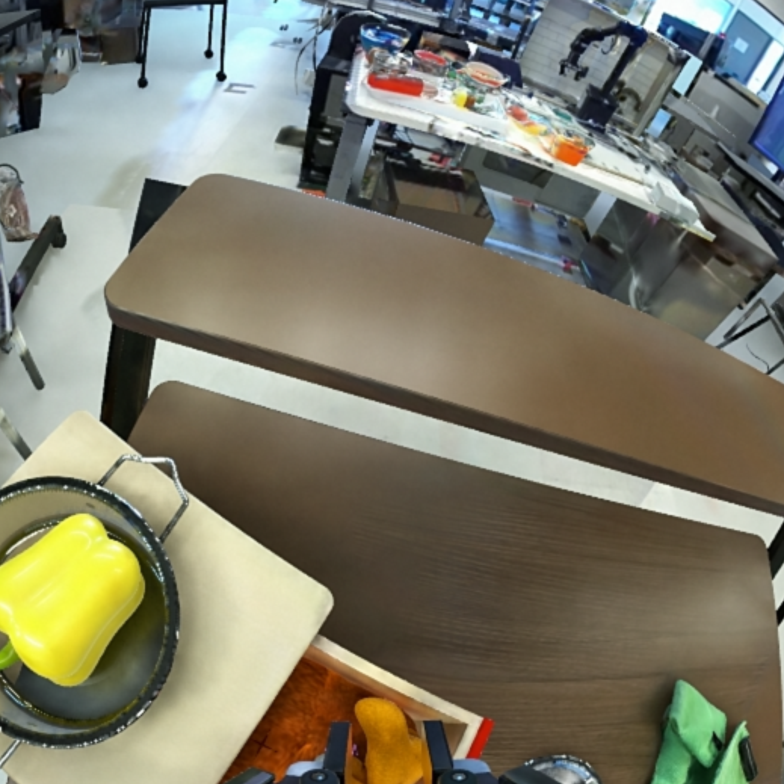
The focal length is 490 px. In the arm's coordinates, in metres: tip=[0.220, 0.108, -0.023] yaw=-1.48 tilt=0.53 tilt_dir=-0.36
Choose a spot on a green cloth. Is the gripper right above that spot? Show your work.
Green cloth: at (691, 769)
Going straight down, the gripper lands at: (380, 740)
Error right in the image ≈ 0.274 m
Error up in the image ≈ -0.075 m
Image right, in the arm's axes = (cos(yaw), sin(yaw)) = (cos(-1.48), sin(-1.48)) = (0.091, -0.996)
Image up, in the arm's axes = (-sin(yaw), cos(yaw)) = (0.996, 0.091)
Move = error right × image right + error up × image up = 0.274 × (0.091, -0.996) + (-0.075) × (0.996, 0.091) = (-0.050, -0.280) m
Goal = tip + move = (0.220, 0.108) + (-0.050, -0.280) = (0.170, -0.172) m
Distance to move = √((-0.050)² + (-0.280)²) = 0.284 m
Lined up (within 0.02 m)? 0.284 ≥ 0.02, so no
